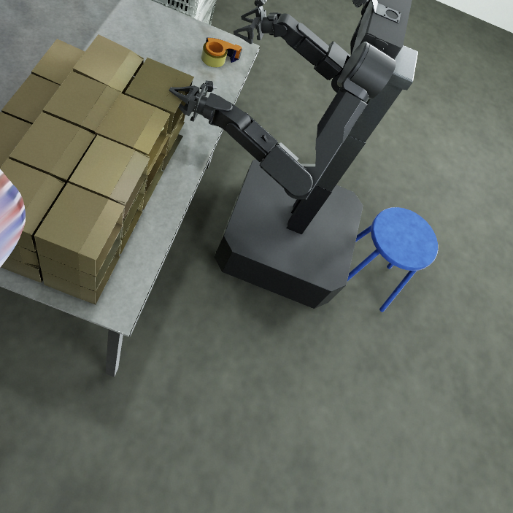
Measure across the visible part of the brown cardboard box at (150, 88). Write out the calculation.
Real size ≈ 16.1 cm
Edges: (132, 79), (179, 104)
Apparent size = sqrt((179 - 132)^2 + (104 - 79)^2) = 53 px
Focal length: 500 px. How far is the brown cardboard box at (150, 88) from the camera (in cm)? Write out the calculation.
Distance from the camera = focal length * real size / apparent size = 500 * 16.1 / 53 = 151.9 cm
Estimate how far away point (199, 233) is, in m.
2.551
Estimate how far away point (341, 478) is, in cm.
213.7
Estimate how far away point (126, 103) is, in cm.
149.2
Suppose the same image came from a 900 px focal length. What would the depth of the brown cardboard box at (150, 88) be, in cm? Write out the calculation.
Distance from the camera = focal length * real size / apparent size = 900 * 16.1 / 53 = 273.4 cm
